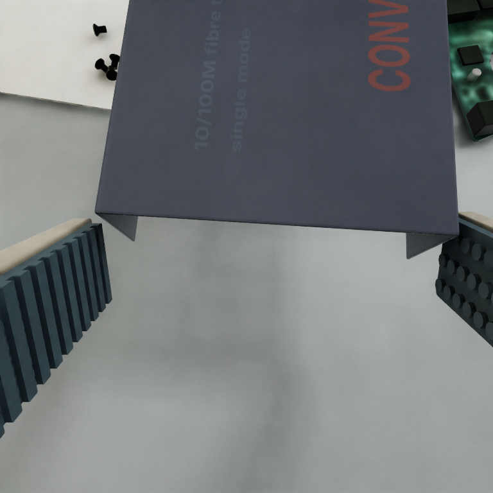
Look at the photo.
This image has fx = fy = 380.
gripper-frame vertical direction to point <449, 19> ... up
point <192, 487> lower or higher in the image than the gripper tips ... lower
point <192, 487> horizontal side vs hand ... left
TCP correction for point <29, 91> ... 107 mm left; 44 mm up
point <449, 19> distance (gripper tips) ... 158 mm
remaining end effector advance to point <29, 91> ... 90 mm
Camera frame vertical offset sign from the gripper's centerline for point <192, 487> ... down
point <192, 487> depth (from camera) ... 135 mm
